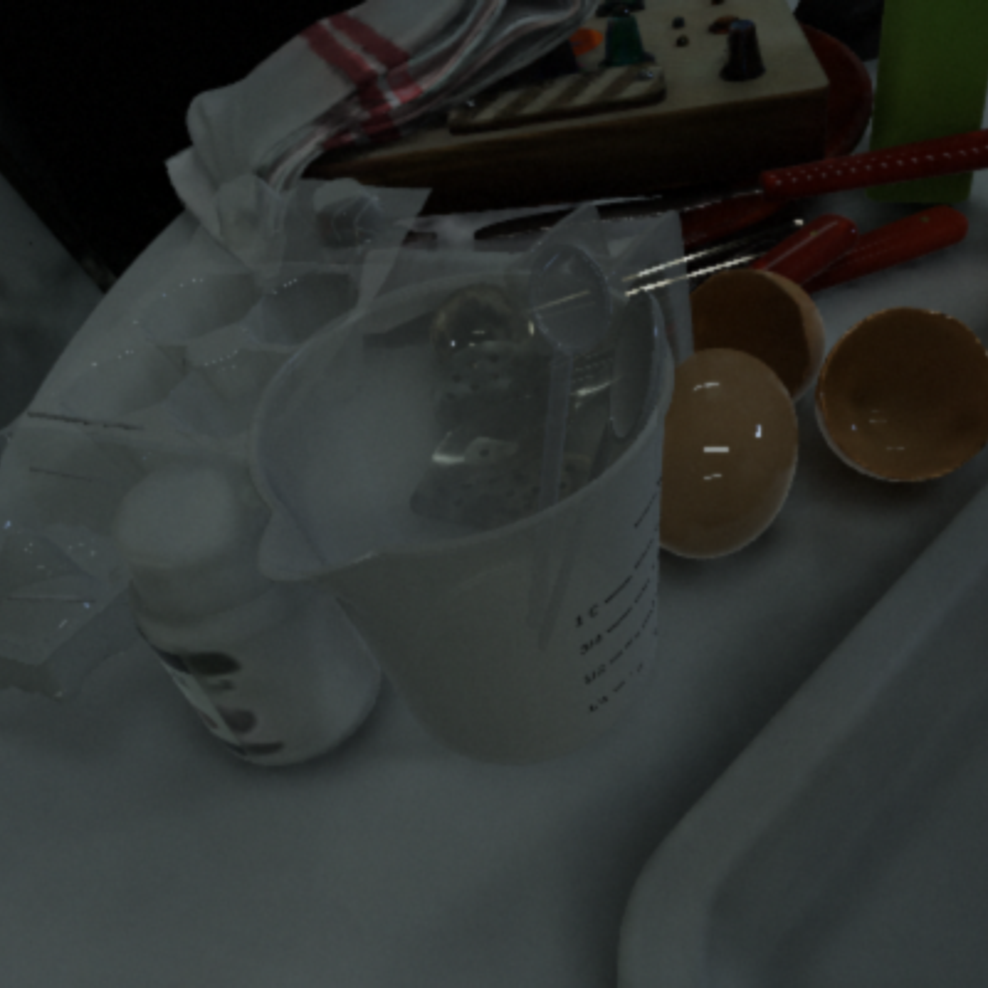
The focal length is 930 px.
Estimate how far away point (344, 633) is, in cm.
21.5
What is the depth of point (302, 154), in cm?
34.6
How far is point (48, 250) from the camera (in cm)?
82.1
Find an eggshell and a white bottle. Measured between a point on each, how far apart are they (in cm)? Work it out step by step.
Eggshell: at (917, 408), depth ~ 26.8 cm
White bottle: at (258, 700), depth ~ 20.6 cm
Difference across the image ~ 18.7 cm
Depth difference = 26.8 - 20.6 = 6.2 cm
Straight-line distance = sqrt(difference across the image**2 + depth difference**2) = sqrt(18.7**2 + 6.2**2) = 19.7 cm
